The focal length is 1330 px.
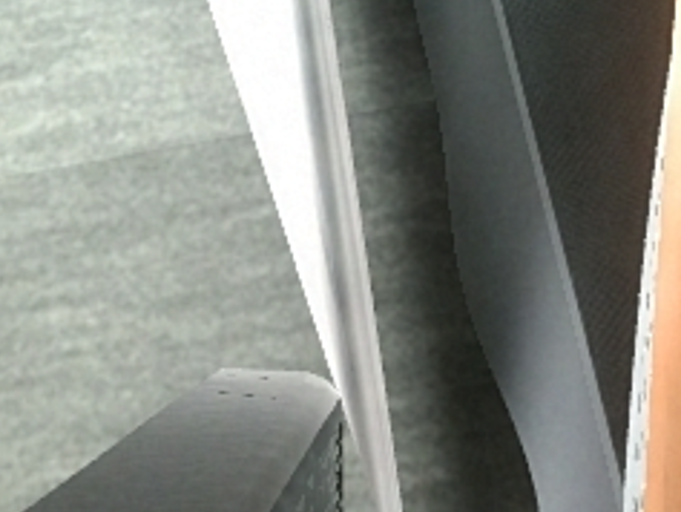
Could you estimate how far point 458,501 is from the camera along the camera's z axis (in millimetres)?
1022

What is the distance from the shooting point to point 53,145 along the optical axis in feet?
3.798

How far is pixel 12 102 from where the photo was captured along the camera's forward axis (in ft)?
3.857

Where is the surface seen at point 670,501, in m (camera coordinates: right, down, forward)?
(0.022, 0.016, 0.088)

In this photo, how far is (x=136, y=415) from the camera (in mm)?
1067

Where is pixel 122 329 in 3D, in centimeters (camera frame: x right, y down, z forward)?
(-17.6, 5.9, 109.4)

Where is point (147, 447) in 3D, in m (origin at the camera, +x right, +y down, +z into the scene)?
(-0.007, 0.007, 0.051)

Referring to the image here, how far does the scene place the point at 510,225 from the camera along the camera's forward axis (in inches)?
14.57

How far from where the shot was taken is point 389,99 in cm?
114.7

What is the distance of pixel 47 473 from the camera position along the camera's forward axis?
1.058 metres

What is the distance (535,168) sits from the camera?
31.8cm

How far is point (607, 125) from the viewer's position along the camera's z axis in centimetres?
30.7
